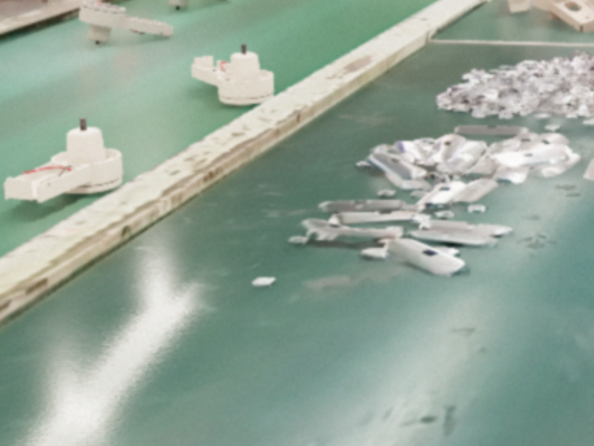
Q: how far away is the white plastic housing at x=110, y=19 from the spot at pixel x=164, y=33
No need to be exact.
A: 2 in.
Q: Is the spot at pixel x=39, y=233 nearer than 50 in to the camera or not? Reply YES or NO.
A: YES.
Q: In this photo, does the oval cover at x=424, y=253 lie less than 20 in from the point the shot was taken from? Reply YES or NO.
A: NO.
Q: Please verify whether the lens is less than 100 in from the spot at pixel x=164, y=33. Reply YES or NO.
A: YES.
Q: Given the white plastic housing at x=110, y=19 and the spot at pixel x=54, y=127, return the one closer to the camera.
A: The spot at pixel x=54, y=127.
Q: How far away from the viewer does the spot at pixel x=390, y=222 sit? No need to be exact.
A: 32 in.
